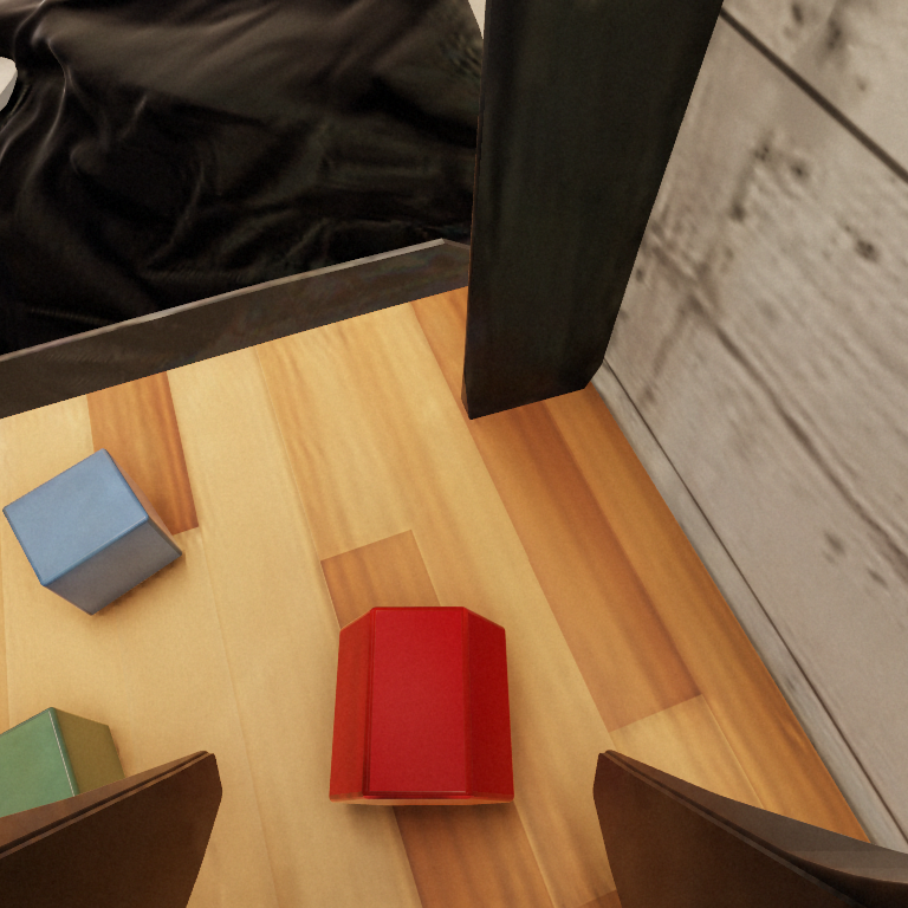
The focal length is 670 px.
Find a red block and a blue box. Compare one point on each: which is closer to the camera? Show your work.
Red block: pixel (399, 678), depth ≈ 14.8 cm
Blue box: pixel (73, 521), depth ≈ 17.8 cm
Depths: 14.8 < 17.8
Answer: red block
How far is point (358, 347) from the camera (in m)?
0.241
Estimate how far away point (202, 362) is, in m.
0.240
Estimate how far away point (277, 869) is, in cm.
16.3
